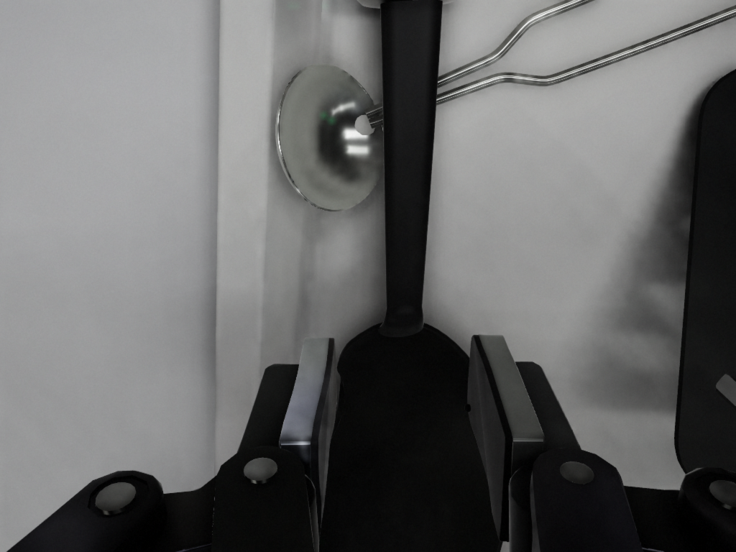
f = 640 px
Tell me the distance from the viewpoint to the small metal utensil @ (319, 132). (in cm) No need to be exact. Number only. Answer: 17
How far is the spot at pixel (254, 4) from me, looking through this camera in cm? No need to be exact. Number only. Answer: 15
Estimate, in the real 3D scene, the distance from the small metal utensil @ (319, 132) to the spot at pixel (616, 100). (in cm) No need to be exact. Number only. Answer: 8
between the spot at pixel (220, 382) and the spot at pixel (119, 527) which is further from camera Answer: spot at pixel (220, 382)
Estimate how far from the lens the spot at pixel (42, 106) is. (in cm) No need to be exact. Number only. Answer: 19
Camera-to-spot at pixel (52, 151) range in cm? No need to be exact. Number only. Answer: 19
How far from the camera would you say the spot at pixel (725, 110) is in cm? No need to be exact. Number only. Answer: 17
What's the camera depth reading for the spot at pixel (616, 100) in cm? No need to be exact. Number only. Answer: 17
